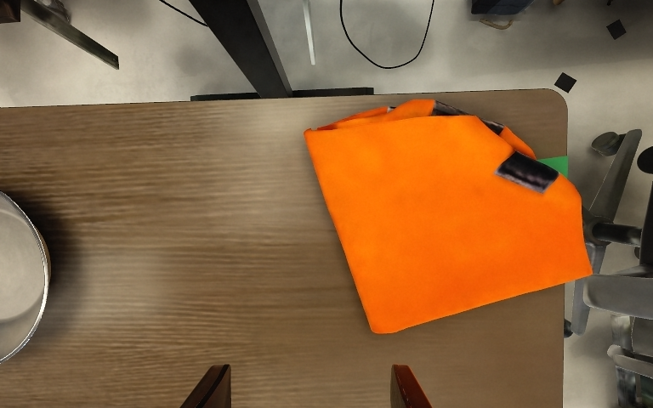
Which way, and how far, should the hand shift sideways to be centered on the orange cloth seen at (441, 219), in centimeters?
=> 8.5 cm to the right
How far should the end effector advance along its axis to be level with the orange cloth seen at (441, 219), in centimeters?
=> About 7.0 cm
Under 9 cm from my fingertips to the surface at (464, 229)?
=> No
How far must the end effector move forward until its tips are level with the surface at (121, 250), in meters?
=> About 0.090 m
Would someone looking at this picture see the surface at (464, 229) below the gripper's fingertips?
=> No
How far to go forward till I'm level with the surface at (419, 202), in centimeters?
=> About 6.8 cm
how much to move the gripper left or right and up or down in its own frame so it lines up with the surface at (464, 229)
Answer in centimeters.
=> 10.1 cm to the right and 5.7 cm up
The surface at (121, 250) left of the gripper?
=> Yes
